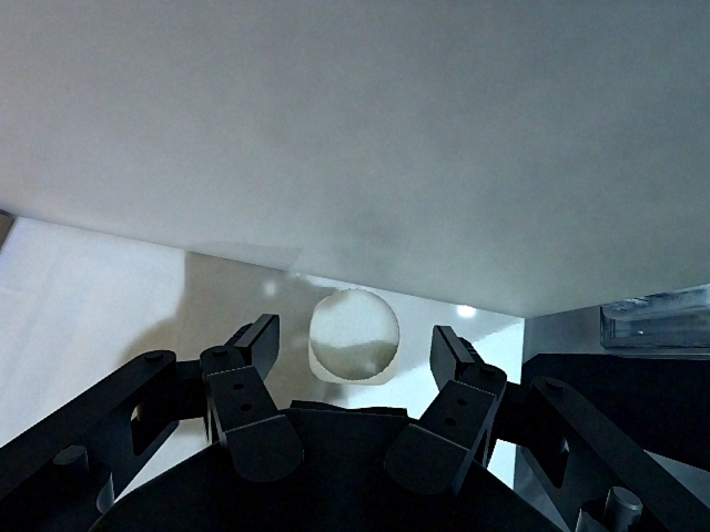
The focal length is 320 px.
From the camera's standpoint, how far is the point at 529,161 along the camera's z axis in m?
0.104

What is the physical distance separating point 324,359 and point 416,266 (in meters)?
0.125

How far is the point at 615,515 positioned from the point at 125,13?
15.6 cm

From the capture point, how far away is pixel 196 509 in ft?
0.181

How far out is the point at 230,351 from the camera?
108 mm

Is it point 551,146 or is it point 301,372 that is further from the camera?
point 301,372

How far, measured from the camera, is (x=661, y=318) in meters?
0.506

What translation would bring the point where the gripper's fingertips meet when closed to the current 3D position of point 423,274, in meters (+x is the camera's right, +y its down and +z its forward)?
(0.054, -0.027, 0.103)

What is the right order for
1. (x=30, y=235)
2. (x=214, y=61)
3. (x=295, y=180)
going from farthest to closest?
(x=30, y=235), (x=295, y=180), (x=214, y=61)

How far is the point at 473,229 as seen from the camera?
0.161 m

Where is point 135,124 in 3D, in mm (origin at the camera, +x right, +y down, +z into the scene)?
(-88, -57, 130)

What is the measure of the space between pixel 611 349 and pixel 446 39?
712mm

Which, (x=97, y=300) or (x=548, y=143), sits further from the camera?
(x=97, y=300)

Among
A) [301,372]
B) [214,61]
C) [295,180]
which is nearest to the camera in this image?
[214,61]

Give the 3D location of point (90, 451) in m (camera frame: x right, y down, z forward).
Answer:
(-0.058, 0.041, 0.071)

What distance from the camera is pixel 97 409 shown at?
3.02 inches

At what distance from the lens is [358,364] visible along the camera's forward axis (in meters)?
0.137

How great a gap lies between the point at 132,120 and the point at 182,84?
0.138 ft

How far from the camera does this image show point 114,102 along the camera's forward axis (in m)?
0.119

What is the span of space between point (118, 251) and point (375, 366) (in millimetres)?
354

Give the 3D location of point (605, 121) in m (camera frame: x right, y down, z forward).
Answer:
(0.064, -0.037, 0.083)

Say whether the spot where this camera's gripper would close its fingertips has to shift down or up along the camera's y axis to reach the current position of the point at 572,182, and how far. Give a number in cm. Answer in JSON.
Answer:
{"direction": "up", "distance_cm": 6.2}

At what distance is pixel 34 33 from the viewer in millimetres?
94

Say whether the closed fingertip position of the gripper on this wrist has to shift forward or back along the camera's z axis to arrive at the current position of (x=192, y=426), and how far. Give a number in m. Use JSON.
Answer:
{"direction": "forward", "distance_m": 0.160}

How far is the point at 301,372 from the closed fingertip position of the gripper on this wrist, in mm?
195

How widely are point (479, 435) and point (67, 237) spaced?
45.9 cm

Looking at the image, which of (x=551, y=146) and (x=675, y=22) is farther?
(x=551, y=146)
